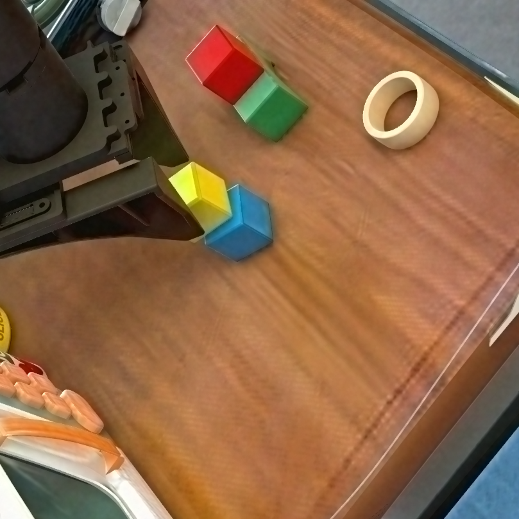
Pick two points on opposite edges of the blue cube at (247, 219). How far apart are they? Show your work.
Physical size: about 4.0 cm
Edges: (227, 257), (260, 197)
Size in pixels = sqrt((260 - 227)^2 + (257 - 197)^2) = 68 px
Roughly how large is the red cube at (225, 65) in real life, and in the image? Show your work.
Physical size: about 4.1 cm
Edges: (199, 43), (250, 87)
Size in pixels = sqrt((250 - 199)^2 + (87 - 43)^2) = 67 px
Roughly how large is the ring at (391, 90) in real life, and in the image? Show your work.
Physical size: about 4.1 cm
Edges: (378, 141), (423, 79)
Size in pixels = sqrt((423 - 378)^2 + (141 - 79)^2) = 77 px
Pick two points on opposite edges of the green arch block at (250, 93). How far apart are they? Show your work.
Physical size: about 3.1 cm
Edges: (234, 107), (275, 74)
Size in pixels = sqrt((275 - 234)^2 + (107 - 74)^2) = 53 px
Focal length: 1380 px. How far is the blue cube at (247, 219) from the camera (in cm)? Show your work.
Depth = focal length * physical size / size in pixels = 1380 * 4.0 / 68 = 81.2 cm
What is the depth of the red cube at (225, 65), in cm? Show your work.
Depth = focal length * physical size / size in pixels = 1380 * 4.1 / 67 = 84.4 cm
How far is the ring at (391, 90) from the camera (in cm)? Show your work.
Depth = focal length * physical size / size in pixels = 1380 * 4.1 / 77 = 73.5 cm
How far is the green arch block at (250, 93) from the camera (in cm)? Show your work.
Depth = focal length * physical size / size in pixels = 1380 * 3.1 / 53 = 80.7 cm
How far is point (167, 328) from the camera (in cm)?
85.4
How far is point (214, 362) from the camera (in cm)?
81.5
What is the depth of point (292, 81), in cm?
85.1
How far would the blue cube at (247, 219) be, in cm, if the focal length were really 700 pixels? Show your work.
Depth = focal length * physical size / size in pixels = 700 * 4.0 / 68 = 41.2 cm
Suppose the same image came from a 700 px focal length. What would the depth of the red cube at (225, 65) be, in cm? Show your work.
Depth = focal length * physical size / size in pixels = 700 * 4.1 / 67 = 42.8 cm
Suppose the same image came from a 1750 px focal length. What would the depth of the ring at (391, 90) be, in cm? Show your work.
Depth = focal length * physical size / size in pixels = 1750 * 4.1 / 77 = 93.2 cm
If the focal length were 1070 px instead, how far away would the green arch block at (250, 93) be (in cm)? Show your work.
Depth = focal length * physical size / size in pixels = 1070 * 3.1 / 53 = 62.6 cm
